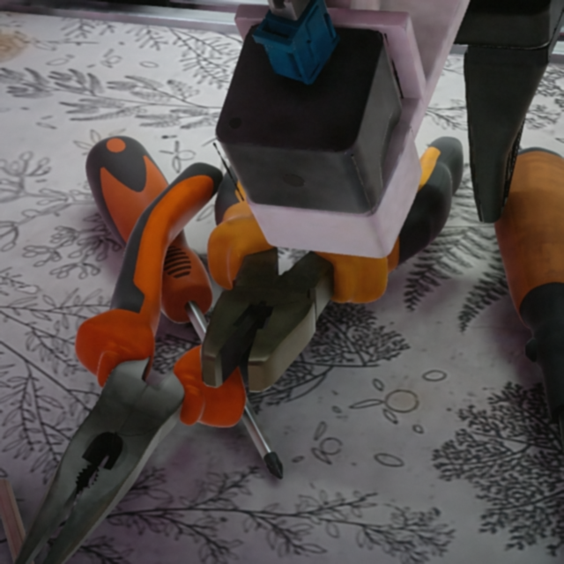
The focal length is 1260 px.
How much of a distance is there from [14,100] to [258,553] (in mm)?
254

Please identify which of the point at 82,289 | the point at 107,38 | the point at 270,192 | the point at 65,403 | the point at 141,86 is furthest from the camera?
the point at 107,38

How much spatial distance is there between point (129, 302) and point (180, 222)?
5.1 cm

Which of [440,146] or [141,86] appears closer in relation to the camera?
[440,146]

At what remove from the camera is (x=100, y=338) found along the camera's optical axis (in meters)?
0.333

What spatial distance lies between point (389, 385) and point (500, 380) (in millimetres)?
32

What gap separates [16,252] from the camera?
42.3 centimetres

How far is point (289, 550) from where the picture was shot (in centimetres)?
31.5

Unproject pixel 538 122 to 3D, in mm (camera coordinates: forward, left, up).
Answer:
(460, -94, 58)

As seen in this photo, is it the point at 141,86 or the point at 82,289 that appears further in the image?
the point at 141,86

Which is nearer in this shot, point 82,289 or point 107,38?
point 82,289

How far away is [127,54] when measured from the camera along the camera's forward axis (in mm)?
526

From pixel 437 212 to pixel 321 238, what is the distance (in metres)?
0.110

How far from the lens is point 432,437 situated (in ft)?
1.120

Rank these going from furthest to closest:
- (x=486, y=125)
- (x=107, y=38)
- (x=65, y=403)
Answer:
(x=107, y=38) > (x=65, y=403) > (x=486, y=125)

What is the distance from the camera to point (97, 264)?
1.357 ft

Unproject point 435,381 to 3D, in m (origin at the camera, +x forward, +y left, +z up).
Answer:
(0.358, -0.044, -0.028)

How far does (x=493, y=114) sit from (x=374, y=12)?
0.082 meters

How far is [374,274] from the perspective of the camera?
1.168 ft

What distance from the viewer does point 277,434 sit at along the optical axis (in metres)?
0.347

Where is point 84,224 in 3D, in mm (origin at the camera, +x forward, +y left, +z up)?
(432, 68, 20)

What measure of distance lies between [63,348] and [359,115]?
16.4 centimetres

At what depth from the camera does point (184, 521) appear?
325mm
